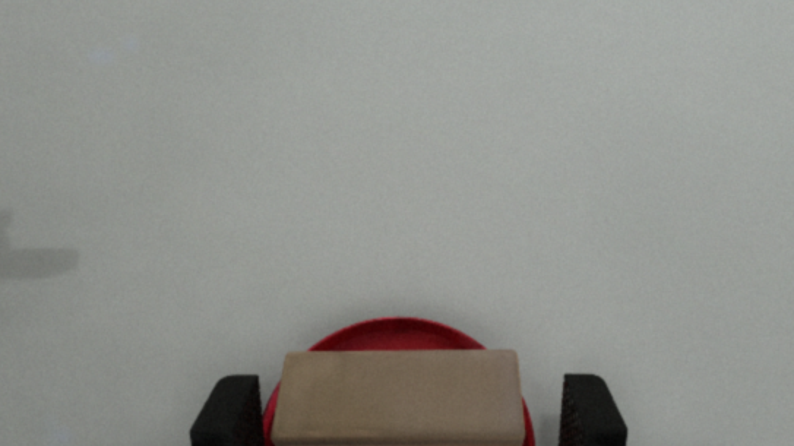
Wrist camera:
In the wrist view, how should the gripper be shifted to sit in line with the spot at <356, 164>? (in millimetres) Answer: Shift 20mm left and 31mm up.
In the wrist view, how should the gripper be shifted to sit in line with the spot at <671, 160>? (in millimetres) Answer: Shift 84mm right and 32mm up.
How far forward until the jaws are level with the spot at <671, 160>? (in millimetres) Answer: Something like 95mm.
